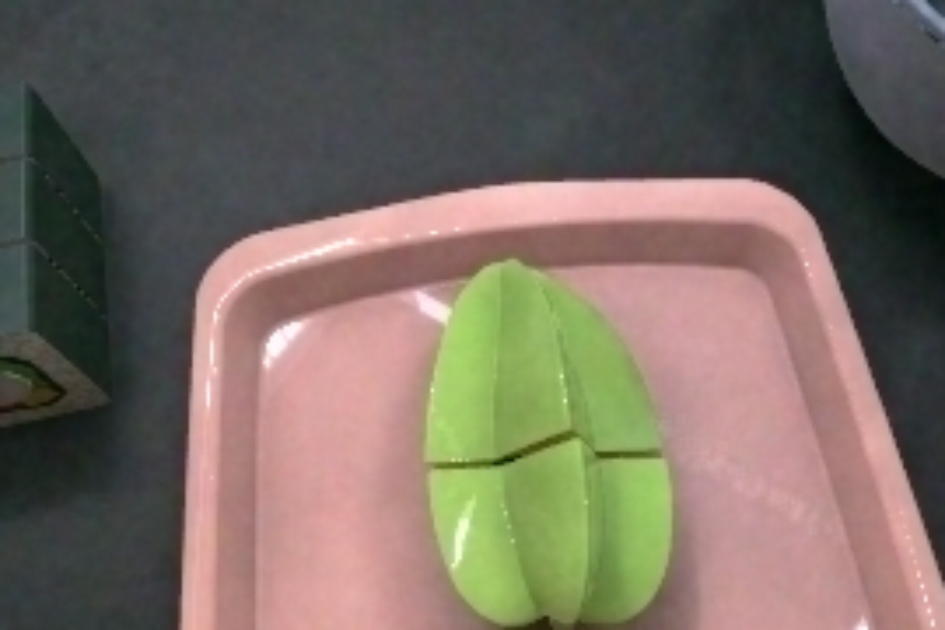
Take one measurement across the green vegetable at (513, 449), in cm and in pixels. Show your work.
True span ≈ 4.6 cm
Opposite edges: (427, 464), (657, 426)
Span in pixels = √((657 − 427)² + (464 − 426)²) = 233 px
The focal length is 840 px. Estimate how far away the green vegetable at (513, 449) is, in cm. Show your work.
Depth = focal length × true span ÷ span in pixels = 840 × 4.6 ÷ 233 = 16.6 cm
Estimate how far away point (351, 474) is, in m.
0.187
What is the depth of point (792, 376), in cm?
19.6
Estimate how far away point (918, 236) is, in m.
0.215
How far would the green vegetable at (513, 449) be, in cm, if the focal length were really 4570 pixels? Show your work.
Depth = focal length × true span ÷ span in pixels = 4570 × 4.6 ÷ 233 = 90.2 cm
